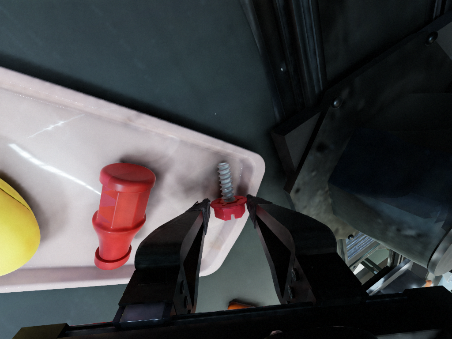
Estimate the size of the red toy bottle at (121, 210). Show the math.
Actual size ≈ 7.8 cm
Edge pixels: (112, 269), (129, 163)
Apparent size = √((129 − 112)² + (269 − 163)²) = 107 px
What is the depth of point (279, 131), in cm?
12.6
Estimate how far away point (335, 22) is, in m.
0.132
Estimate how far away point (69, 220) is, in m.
0.117
